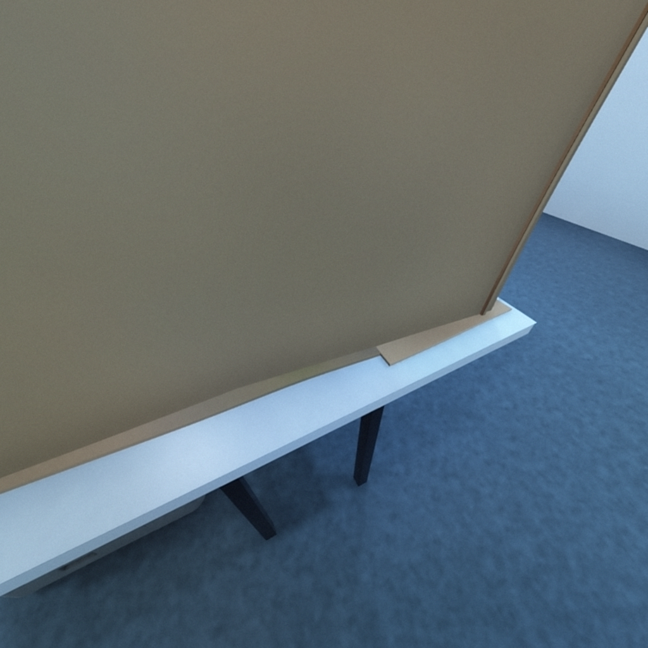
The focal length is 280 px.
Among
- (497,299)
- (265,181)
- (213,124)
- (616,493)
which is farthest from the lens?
(616,493)

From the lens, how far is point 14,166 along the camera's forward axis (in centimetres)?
14.0

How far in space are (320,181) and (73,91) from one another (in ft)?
0.440

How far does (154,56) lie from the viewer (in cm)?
13.4

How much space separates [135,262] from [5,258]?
62mm

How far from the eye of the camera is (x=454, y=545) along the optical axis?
2.652ft

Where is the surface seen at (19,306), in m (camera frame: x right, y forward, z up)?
(-0.194, 0.178, 0.011)

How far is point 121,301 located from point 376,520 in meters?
0.948

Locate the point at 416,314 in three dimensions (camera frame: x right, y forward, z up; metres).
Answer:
(0.114, 0.346, 0.011)

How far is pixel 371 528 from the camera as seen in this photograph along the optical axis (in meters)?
0.842

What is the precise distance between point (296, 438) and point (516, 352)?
1393 millimetres

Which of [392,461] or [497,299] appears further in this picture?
[392,461]

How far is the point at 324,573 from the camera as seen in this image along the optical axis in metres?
0.772

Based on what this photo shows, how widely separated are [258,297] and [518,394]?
4.226ft

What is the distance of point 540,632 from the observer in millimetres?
683

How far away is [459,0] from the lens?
0.525 ft

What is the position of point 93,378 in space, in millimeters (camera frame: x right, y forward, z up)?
(-191, 232, -45)

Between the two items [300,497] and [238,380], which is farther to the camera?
[300,497]

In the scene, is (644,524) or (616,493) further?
(616,493)

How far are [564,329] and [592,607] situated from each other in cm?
111.9

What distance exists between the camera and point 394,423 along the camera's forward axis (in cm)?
108.1

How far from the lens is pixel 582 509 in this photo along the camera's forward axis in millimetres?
862

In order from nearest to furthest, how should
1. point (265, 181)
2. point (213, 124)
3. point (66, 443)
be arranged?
point (213, 124) → point (265, 181) → point (66, 443)
